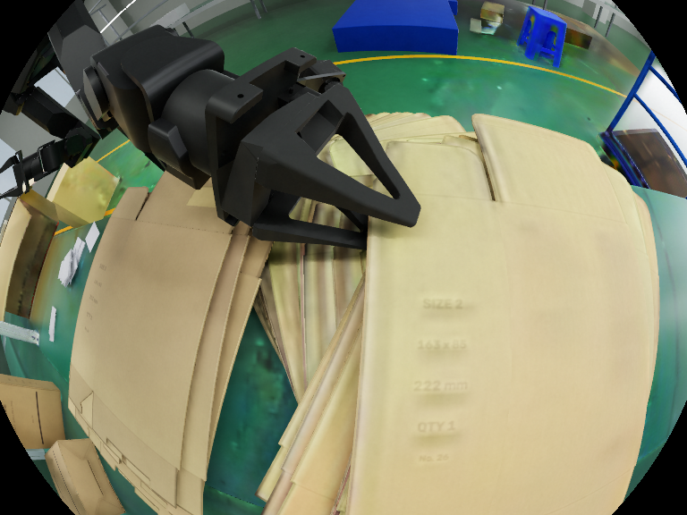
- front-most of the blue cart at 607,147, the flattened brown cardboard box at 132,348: the flattened brown cardboard box
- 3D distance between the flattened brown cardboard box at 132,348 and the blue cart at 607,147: 74 inches
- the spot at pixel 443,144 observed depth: 7 inches
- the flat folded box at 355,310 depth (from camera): 6 inches
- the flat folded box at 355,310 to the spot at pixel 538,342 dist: 5 inches
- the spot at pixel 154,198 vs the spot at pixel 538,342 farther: the spot at pixel 154,198
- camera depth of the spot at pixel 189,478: 5 inches
